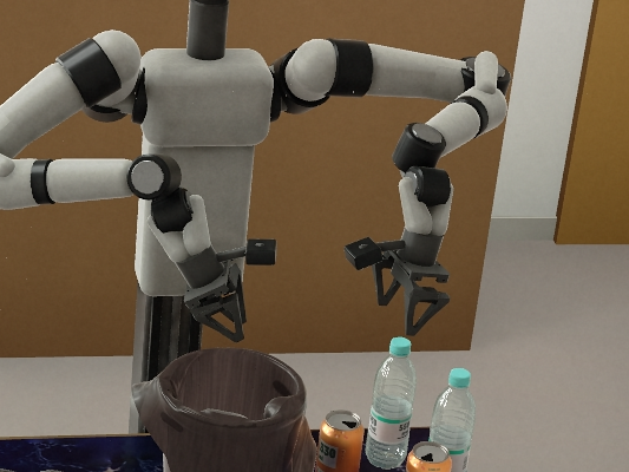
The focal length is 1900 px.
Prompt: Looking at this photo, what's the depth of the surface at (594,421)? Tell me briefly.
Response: It's about 4.6 m away.

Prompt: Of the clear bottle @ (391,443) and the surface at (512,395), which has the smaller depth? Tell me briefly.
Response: The clear bottle @ (391,443) is closest.

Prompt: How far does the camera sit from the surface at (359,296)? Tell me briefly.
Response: About 4.7 m from the camera.

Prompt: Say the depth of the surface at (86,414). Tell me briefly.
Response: 4.4 m or so.

